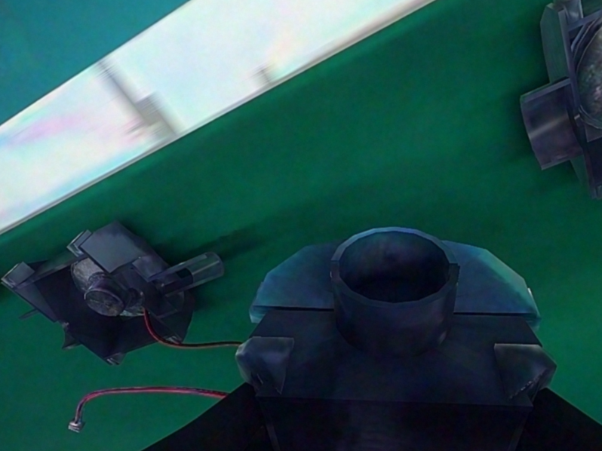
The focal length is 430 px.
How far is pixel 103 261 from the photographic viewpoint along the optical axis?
0.215 meters

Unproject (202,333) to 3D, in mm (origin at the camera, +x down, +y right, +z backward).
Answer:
(70, -61, -277)

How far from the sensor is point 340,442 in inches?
3.49

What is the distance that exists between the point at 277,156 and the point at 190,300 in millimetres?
103

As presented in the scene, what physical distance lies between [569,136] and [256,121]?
125 mm

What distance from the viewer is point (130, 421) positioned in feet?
1.152

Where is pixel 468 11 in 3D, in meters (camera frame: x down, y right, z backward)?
(-0.076, 0.061, -0.155)

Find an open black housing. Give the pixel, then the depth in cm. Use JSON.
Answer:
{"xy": [124, 294], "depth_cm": 23.9}

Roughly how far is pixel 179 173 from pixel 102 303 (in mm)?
83

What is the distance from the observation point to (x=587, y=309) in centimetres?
21.5

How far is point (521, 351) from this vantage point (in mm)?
81

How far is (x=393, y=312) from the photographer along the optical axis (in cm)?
7.9

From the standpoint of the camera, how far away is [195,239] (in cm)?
23.5

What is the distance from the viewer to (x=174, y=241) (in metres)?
0.239

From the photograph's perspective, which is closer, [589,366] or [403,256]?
[403,256]

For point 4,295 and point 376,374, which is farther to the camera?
point 4,295

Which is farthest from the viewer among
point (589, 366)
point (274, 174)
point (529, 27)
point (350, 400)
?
point (589, 366)

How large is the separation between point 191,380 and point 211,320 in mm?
69
